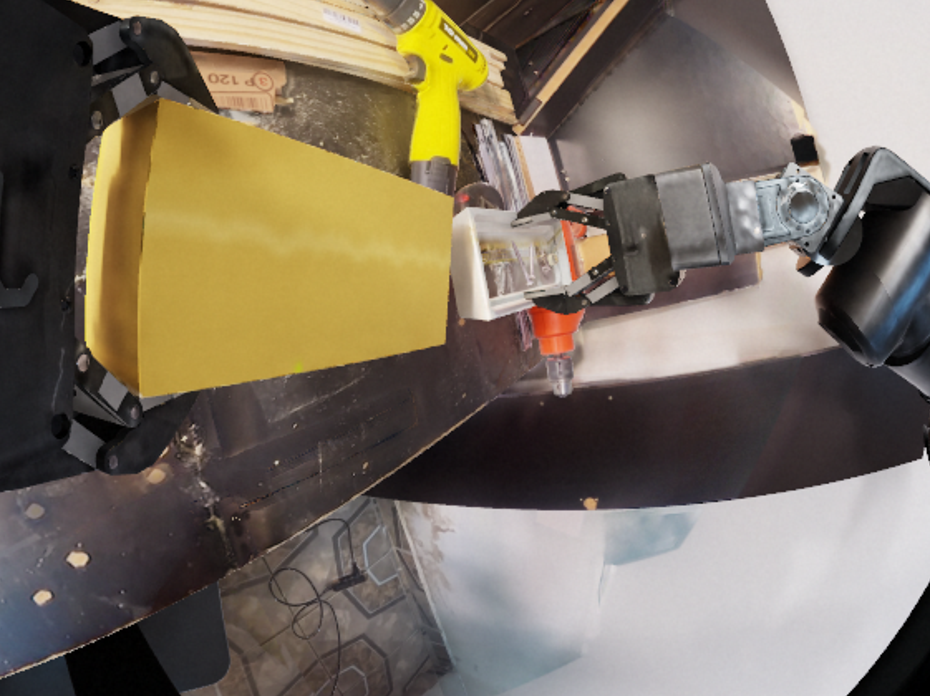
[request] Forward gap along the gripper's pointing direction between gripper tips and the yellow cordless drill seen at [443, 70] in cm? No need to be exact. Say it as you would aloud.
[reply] Twenty-five centimetres.
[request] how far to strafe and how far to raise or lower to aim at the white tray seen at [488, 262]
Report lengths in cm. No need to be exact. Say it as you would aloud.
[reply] Thirteen centimetres right and zero centimetres down.
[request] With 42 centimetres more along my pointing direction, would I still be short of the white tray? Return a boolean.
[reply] False
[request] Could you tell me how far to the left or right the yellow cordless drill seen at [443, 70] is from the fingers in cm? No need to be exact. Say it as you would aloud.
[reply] Nine centimetres right.
